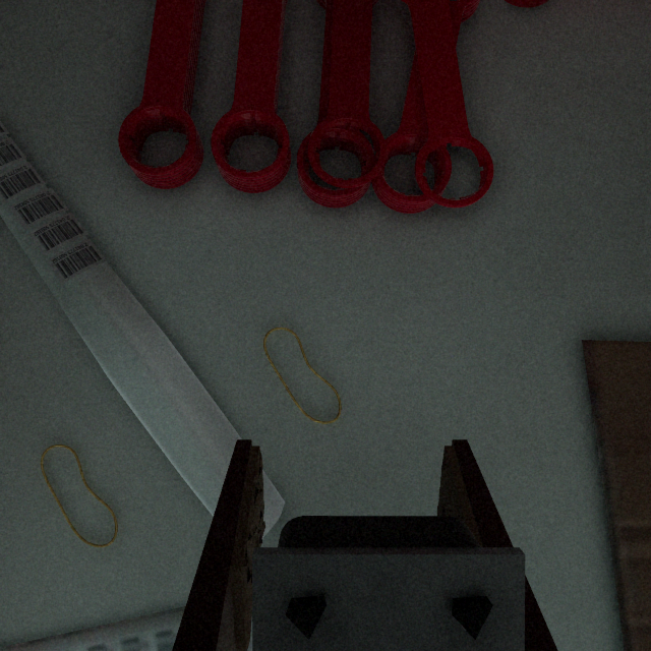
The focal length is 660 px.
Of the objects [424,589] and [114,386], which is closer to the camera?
[424,589]

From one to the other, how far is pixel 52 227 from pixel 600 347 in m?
0.287

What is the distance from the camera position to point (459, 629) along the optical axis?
6.6 cm

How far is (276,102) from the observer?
1.151 ft

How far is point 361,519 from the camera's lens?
0.082 meters

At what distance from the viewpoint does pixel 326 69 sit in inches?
13.62

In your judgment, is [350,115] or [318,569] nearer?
[318,569]

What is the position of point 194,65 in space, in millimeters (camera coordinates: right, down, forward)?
(-70, -140, 358)

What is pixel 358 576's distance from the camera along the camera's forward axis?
0.216 ft

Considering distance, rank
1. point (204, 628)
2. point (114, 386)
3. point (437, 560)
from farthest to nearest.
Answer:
point (114, 386), point (204, 628), point (437, 560)

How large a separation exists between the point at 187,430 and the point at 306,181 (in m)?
0.137

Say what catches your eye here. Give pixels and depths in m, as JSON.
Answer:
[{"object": "barcode sticker", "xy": [42, 236], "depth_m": 0.343}, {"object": "white barcode label strip", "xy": [201, 449], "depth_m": 0.325}, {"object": "flat red bar", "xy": [454, 130], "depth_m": 0.337}]

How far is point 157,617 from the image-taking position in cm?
31.6

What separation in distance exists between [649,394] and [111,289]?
0.907 ft

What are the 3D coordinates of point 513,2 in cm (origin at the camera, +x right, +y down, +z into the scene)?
(10.5, -18.1, 37.2)

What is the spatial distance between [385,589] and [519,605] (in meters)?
0.013

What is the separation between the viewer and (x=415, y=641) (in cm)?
6.6

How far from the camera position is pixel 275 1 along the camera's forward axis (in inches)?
13.73
